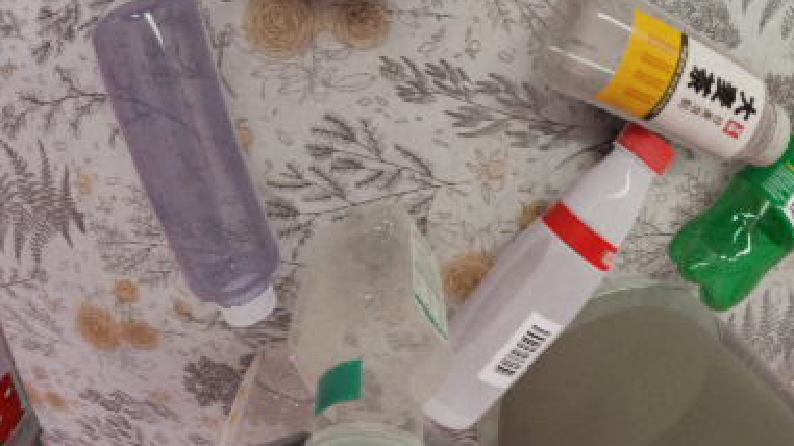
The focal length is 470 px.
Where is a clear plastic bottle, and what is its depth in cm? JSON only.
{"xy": [359, 305], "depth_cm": 16.7}
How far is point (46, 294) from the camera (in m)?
0.292
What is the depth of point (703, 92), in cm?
17.1
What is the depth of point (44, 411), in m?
0.361
